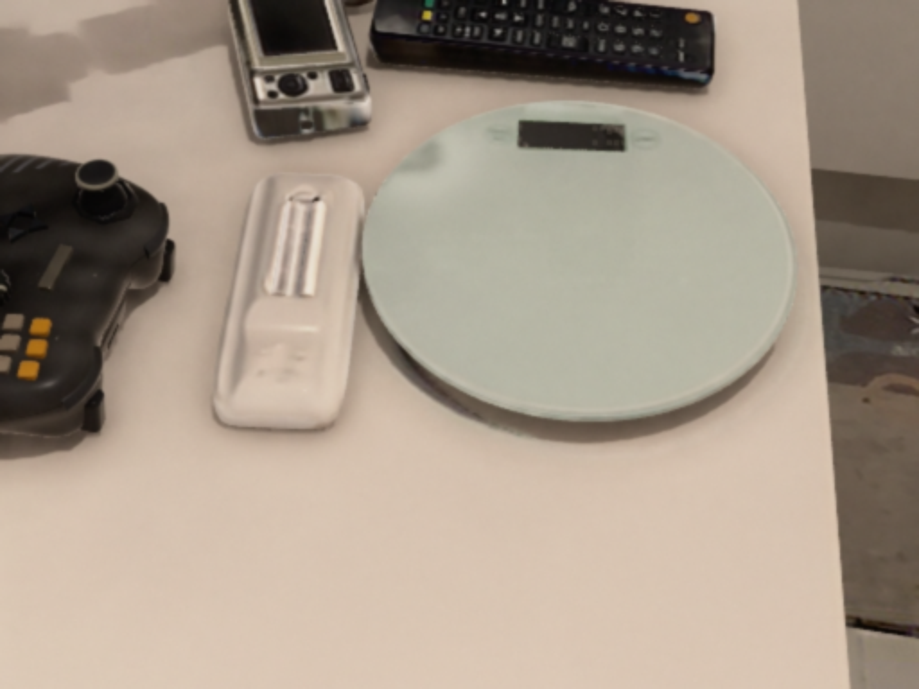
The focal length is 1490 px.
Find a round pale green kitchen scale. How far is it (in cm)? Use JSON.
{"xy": [659, 298], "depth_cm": 62.5}
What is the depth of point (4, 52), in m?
0.75
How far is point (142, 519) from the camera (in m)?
0.57
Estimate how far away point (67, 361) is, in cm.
57.3
